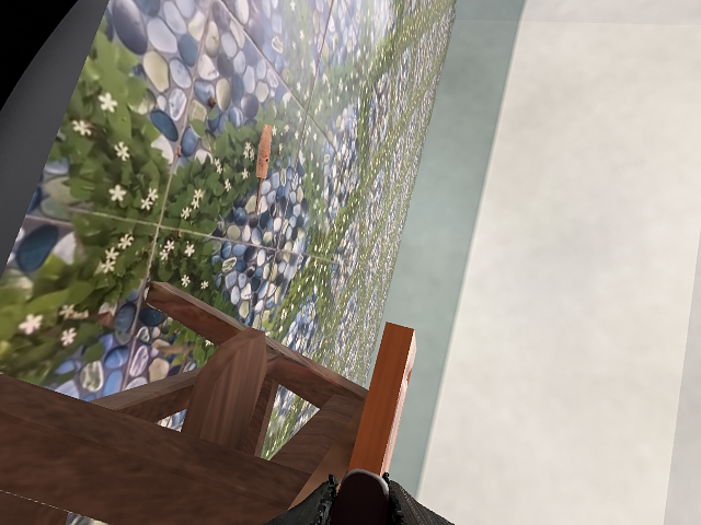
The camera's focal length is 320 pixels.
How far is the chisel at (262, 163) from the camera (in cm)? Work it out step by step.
Actual span ≈ 19.6 cm
Edges: (256, 213), (267, 124)
Span in pixels = √((267 - 256)² + (213 - 124)²) = 90 px
Distance = focal length · actual span / span in pixels = 320 · 19.6 / 90 = 69.7 cm
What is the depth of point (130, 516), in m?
0.17
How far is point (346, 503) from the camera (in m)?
0.10
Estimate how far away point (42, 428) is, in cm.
16.6
